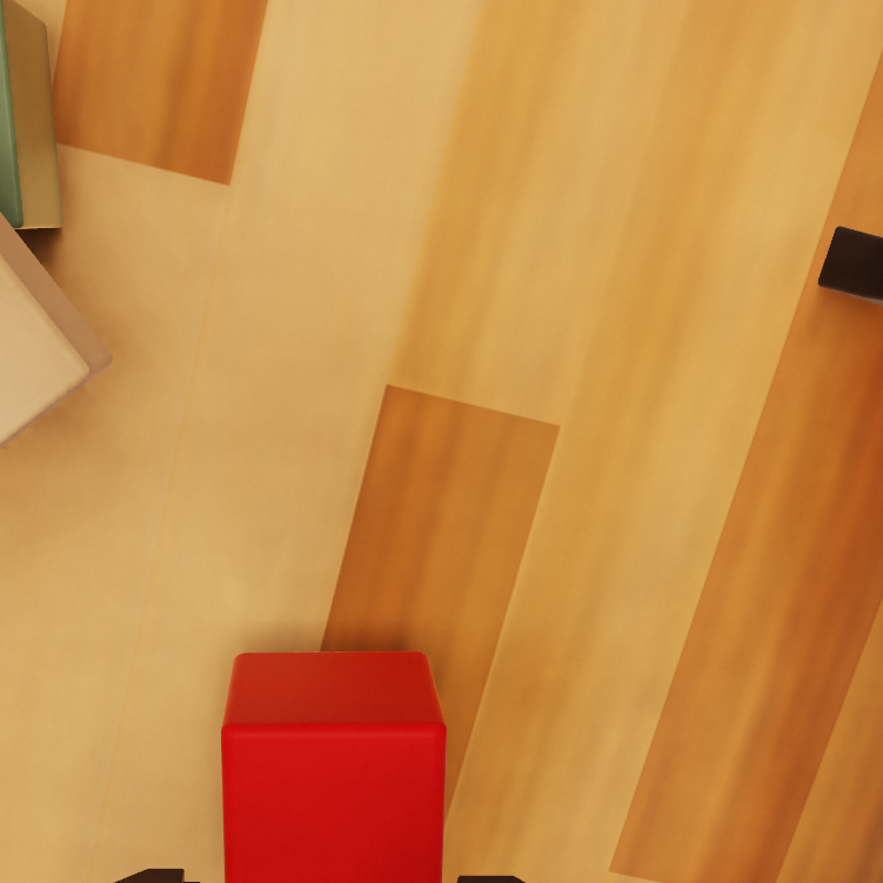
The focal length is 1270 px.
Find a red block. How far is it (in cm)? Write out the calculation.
Location: (342, 729)
Edge pixels: (222, 785), (445, 785)
Size in the image = 445 - 222 = 223 px
Real size ~ 3.0 cm
Depth = focal length * real size / size in the image = 1270 * 3.0 / 223 = 17.1 cm
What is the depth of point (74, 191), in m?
0.194
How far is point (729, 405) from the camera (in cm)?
20.3
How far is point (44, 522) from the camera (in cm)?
20.9
